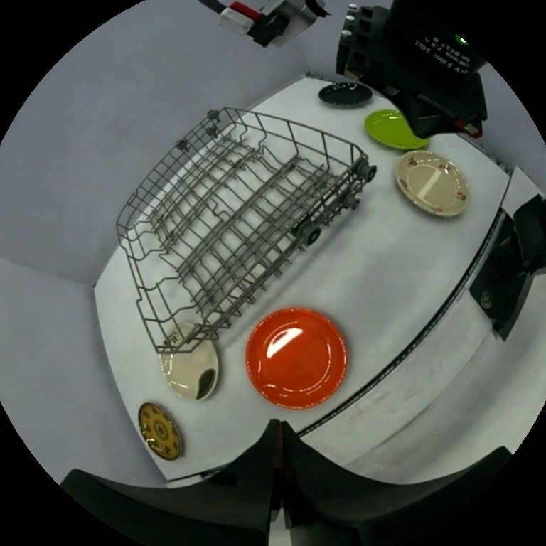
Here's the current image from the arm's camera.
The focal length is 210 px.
The beige plate @ (428, 188) lies at a distance from the surface at (294, 360) of about 37.1 cm.
The picture puts the red orange plate @ (292, 364) at a depth of 28.7 cm.
As the crow flies, the red orange plate @ (292, 364) to the grey wire dish rack @ (308, 233) is 18.9 cm.
From the surface at (209, 353) to the surface at (305, 218) it is 27.5 cm.
